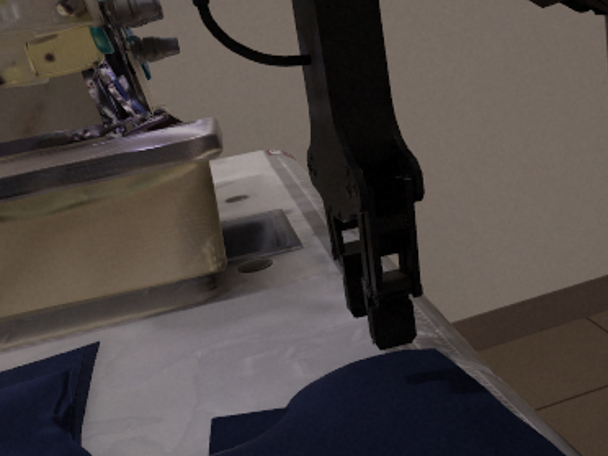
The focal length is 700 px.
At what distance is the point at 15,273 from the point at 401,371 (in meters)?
0.252

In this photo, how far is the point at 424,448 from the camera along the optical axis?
0.800 feet

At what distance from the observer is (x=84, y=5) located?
46.8 centimetres

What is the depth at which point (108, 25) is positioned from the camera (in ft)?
1.680

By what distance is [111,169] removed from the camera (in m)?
0.421

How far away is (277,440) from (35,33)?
335 mm

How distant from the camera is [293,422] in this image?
11.14 inches

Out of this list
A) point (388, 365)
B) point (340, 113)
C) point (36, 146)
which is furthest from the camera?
point (36, 146)

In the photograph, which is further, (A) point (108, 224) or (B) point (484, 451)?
(A) point (108, 224)

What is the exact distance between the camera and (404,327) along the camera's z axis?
285 mm

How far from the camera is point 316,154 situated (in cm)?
31.1

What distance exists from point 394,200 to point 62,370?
8.38 inches

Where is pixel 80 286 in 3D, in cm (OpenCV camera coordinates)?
(-13.5, 3.6, 44.2)

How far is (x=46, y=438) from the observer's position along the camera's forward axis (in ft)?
1.023

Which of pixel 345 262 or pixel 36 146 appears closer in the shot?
pixel 345 262

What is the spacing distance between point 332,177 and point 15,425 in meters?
0.184

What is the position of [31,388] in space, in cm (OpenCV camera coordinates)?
(-13.6, 8.0, 36.6)

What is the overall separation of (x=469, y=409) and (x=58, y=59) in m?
0.348

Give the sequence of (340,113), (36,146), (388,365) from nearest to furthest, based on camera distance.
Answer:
(340,113)
(388,365)
(36,146)

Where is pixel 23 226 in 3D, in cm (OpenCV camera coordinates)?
(-16.3, -0.1, 42.6)

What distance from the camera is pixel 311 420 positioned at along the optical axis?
0.279m
